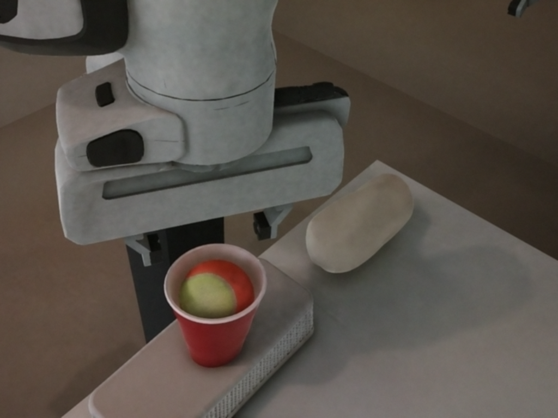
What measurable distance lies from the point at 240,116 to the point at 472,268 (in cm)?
49.4

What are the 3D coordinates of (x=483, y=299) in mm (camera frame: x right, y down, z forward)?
(248, 109, 677)

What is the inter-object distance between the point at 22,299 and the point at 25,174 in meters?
0.518

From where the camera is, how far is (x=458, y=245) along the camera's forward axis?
73.6 cm

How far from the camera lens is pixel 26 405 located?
1.323 meters

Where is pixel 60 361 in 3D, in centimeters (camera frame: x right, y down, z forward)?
(-55.1, 38.5, 140.6)

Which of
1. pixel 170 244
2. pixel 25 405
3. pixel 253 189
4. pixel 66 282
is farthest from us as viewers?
pixel 66 282

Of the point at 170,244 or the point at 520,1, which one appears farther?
the point at 170,244

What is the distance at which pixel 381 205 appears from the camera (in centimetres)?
65.1

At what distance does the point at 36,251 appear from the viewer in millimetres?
1648

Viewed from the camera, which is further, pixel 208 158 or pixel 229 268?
pixel 229 268

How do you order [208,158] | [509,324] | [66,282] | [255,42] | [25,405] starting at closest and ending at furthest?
[255,42]
[208,158]
[509,324]
[25,405]
[66,282]

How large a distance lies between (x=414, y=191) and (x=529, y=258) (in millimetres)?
177

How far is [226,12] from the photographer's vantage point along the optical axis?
268 millimetres

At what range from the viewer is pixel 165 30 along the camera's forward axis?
0.274m

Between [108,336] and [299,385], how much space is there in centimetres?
100.7

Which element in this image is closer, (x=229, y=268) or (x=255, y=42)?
(x=255, y=42)

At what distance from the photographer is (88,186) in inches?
13.30

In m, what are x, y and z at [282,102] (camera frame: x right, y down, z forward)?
(0.002, -0.070, 0.365)

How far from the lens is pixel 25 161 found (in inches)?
75.45

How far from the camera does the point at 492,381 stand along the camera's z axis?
601mm

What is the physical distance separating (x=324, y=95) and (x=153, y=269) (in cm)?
79.5

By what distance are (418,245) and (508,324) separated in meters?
0.145
